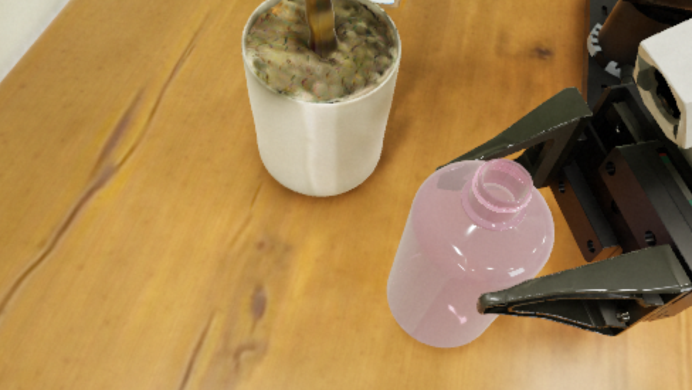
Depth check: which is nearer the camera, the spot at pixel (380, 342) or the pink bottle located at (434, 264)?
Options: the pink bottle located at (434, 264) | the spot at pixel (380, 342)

the pink bottle located at (434, 264)

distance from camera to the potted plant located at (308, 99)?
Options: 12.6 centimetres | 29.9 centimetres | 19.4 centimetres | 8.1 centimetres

29.9 centimetres

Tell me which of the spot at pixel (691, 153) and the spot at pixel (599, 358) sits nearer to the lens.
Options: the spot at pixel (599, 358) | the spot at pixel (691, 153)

the spot at pixel (691, 153)

